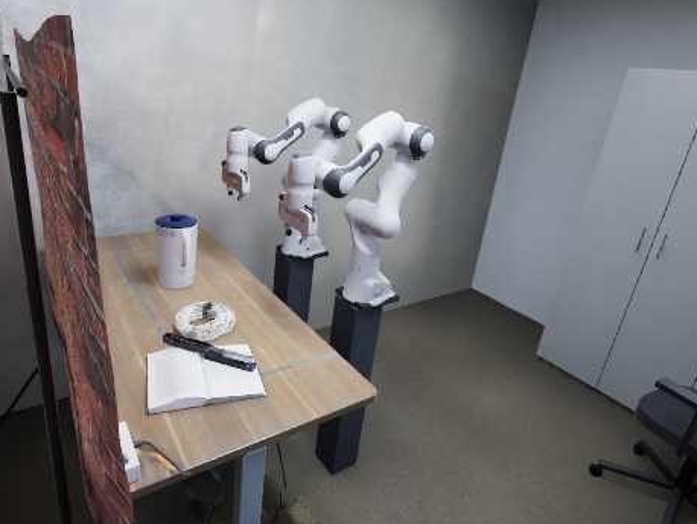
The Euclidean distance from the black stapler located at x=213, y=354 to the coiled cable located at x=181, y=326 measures 19 centimeters.
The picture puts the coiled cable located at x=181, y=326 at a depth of 141 centimeters.
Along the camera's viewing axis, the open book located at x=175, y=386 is 116 centimeters out.
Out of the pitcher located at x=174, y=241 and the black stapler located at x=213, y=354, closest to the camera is the black stapler.
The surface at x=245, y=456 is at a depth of 110 centimeters.
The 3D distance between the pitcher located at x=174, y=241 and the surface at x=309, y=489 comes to 124 centimeters.
